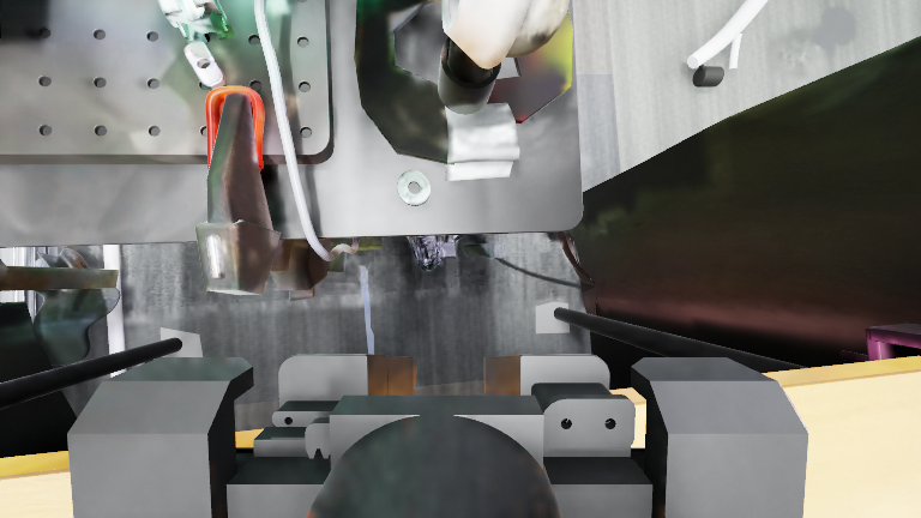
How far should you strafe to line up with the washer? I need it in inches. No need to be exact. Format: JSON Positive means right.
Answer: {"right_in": -1}
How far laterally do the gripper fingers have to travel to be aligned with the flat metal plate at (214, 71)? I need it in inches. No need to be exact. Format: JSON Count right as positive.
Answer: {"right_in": -5}
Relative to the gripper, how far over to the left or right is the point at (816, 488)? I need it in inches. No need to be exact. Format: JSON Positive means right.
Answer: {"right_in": 9}
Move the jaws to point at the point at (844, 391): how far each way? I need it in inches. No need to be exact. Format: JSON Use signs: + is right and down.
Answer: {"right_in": 10, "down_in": 1}
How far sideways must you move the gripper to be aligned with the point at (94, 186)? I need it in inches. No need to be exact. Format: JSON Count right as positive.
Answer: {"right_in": -8}
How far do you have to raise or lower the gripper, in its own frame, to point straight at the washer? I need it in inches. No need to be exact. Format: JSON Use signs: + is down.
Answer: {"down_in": -4}
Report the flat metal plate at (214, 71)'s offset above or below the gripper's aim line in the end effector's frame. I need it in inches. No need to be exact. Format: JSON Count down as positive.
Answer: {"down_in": -6}
